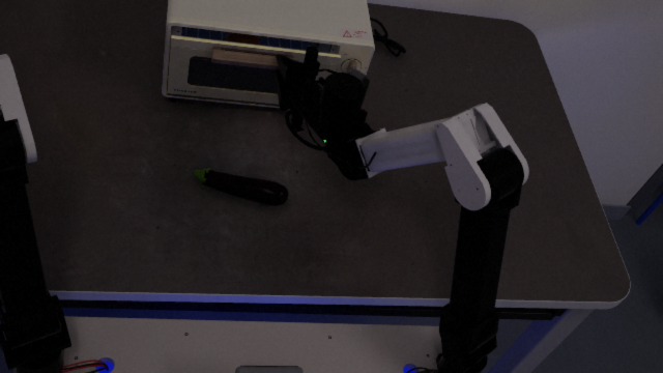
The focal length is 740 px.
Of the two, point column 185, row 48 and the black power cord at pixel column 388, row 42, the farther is the black power cord at pixel column 388, row 42.
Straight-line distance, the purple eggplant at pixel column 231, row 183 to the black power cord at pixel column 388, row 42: 0.53 m.
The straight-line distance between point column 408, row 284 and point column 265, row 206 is 0.28 m.
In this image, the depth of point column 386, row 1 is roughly 1.73 m.
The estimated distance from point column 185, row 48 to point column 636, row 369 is 1.65 m.
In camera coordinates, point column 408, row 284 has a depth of 1.26 m.
